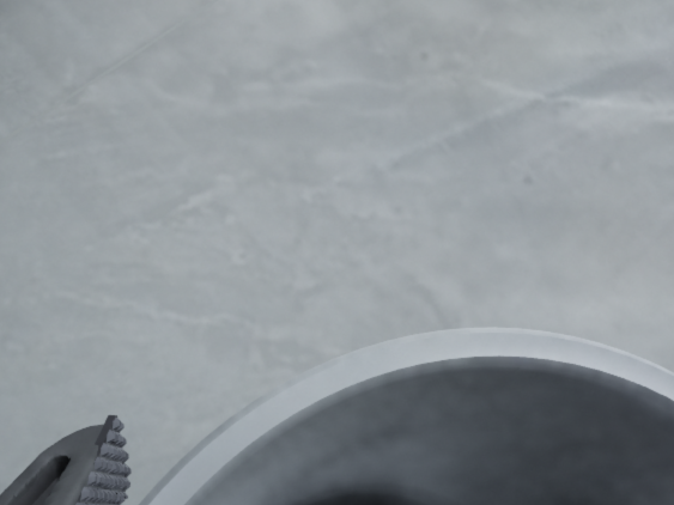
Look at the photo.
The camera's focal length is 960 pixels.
how far away is the spot at pixel <78, 56> from the camera in this shot
Tell me briefly. Answer: Around 526 millimeters.
Need the closer of the spot at pixel <591, 457> and the spot at pixel <570, 90> to the camera. Tell me briefly. Answer: Should be the spot at pixel <591, 457>.
Give the depth of the spot at pixel <293, 169> relative to the camera. Answer in a sentence. Answer: It's about 526 millimeters away.
Give an estimate of the distance between the spot at pixel <293, 169> and the spot at pixel <570, 90>. Tell me briefly. Answer: Just about 177 millimeters.
